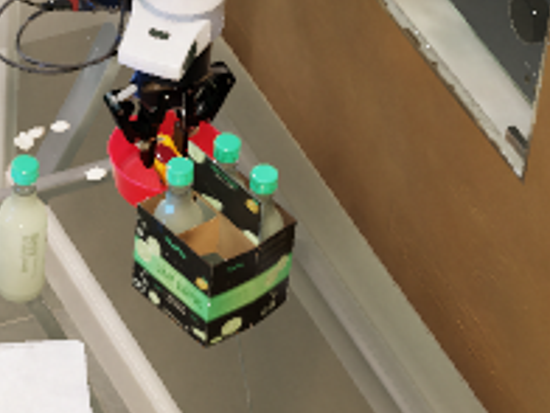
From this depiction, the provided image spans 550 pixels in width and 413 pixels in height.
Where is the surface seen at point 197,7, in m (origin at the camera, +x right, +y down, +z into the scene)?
(-0.073, -0.190, 3.292)

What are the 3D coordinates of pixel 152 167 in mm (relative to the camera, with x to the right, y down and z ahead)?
(-123, -39, 3470)

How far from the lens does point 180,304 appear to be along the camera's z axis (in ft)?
10.934

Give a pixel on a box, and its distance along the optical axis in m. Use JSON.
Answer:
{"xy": [262, 265], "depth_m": 3.310}

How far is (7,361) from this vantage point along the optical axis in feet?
10.821

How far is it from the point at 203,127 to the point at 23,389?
38.2 cm

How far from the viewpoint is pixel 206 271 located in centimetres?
327.0

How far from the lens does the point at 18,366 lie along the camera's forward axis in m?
3.292

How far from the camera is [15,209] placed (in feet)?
10.776

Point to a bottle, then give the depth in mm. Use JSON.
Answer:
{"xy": [26, 268], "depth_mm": 3323}

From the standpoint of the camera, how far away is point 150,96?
3.398m

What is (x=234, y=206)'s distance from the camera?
3.289 metres

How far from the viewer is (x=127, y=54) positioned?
3.289 m

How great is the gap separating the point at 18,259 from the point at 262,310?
24.4cm
